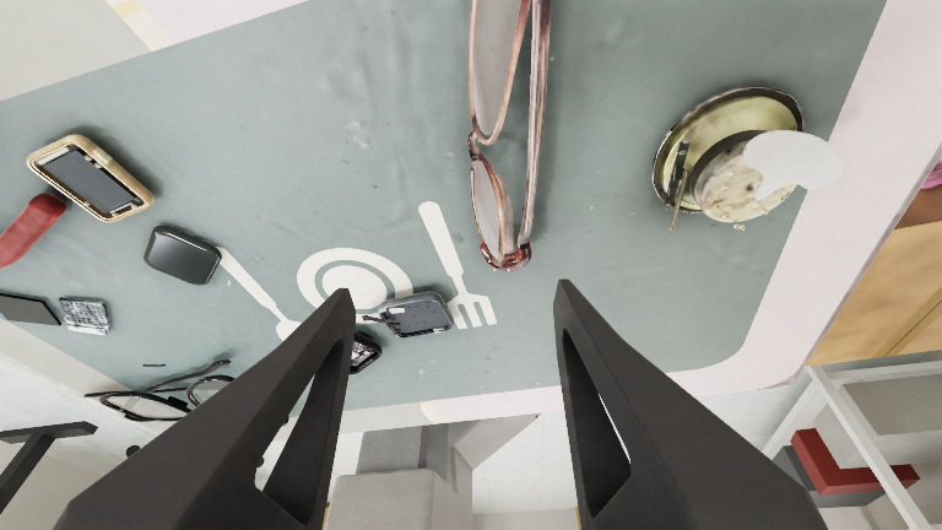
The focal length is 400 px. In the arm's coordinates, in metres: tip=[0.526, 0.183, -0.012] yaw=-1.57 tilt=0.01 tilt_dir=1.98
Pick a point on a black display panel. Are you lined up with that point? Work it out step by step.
Black display panel: at (32, 311)
Spot straight below the gripper: (460, 157)
Gap right in the image ≈ -0.292 m
Gap up in the image ≈ -0.117 m
Image right, in the arm's axes = (cos(yaw), sin(yaw)) = (cos(-1.57), sin(-1.57)) = (0.001, -1.000)
Image up, in the arm's axes = (-sin(yaw), cos(yaw)) = (1.000, 0.001)
Move = gap right × image right + gap up × image up = -0.292 × (0.001, -1.000) + (-0.117) × (1.000, 0.001) = (-0.117, 0.292) m
Goal = tip + move = (0.526, 0.183) + (-0.117, 0.292) = (0.409, 0.475) m
Length of the move = √((-0.117)² + 0.292²) = 0.315 m
Lined up (within 0.02 m)? 0.315 ≥ 0.02, so no
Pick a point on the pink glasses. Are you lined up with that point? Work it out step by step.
Pink glasses: at (487, 81)
Spot straight below the gripper: (460, 157)
Gap right in the image ≈ 0.011 m
Gap up in the image ≈ 0.041 m
Image right, in the arm's axes = (cos(yaw), sin(yaw)) = (cos(-1.57), sin(-1.57)) = (0.001, -1.000)
Image up, in the arm's axes = (-sin(yaw), cos(yaw)) = (1.000, 0.001)
Move = gap right × image right + gap up × image up = 0.011 × (0.001, -1.000) + 0.041 × (1.000, 0.001) = (0.041, -0.011) m
Goal = tip + move = (0.526, 0.183) + (0.041, -0.011) = (0.567, 0.172) m
Length of the move = √(0.041² + (-0.011)²) = 0.042 m
Lined up (within 0.02 m)? 0.042 ≥ 0.02, so no
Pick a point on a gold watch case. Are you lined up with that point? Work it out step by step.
Gold watch case: at (104, 185)
Spot straight below the gripper: (460, 157)
Gap right in the image ≈ -0.172 m
Gap up in the image ≈ -0.012 m
Image right, in the arm's axes = (cos(yaw), sin(yaw)) = (cos(-1.57), sin(-1.57)) = (0.001, -1.000)
Image up, in the arm's axes = (-sin(yaw), cos(yaw)) = (1.000, 0.001)
Move = gap right × image right + gap up × image up = -0.172 × (0.001, -1.000) + (-0.012) × (1.000, 0.001) = (-0.012, 0.172) m
Goal = tip + move = (0.526, 0.183) + (-0.012, 0.172) = (0.514, 0.355) m
Length of the move = √((-0.012)² + 0.172²) = 0.172 m
Lined up (within 0.02 m)? 0.172 ≥ 0.02, so no
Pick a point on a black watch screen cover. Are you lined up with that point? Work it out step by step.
Black watch screen cover: at (158, 254)
Spot straight below the gripper: (460, 157)
Gap right in the image ≈ -0.175 m
Gap up in the image ≈ -0.061 m
Image right, in the arm's axes = (cos(yaw), sin(yaw)) = (cos(-1.57), sin(-1.57)) = (0.001, -1.000)
Image up, in the arm's axes = (-sin(yaw), cos(yaw)) = (1.000, 0.001)
Move = gap right × image right + gap up × image up = -0.175 × (0.001, -1.000) + (-0.061) × (1.000, 0.001) = (-0.061, 0.175) m
Goal = tip + move = (0.526, 0.183) + (-0.061, 0.175) = (0.465, 0.358) m
Length of the move = √((-0.061)² + 0.175²) = 0.185 m
Lined up (within 0.02 m)? 0.185 ≥ 0.02, so no
